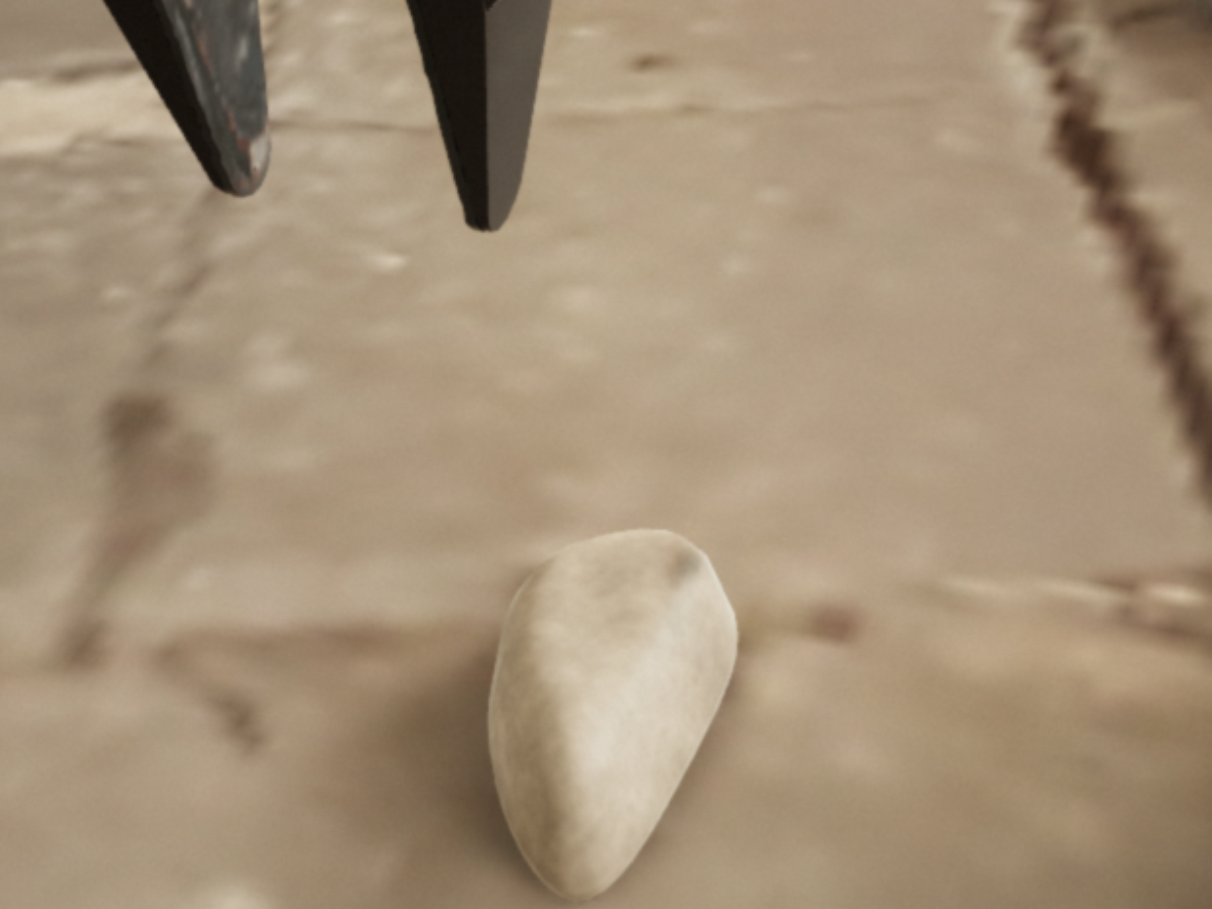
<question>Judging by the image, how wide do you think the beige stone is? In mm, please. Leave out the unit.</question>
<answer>26</answer>
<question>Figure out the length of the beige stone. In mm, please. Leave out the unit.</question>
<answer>44</answer>
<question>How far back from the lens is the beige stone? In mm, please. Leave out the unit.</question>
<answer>251</answer>
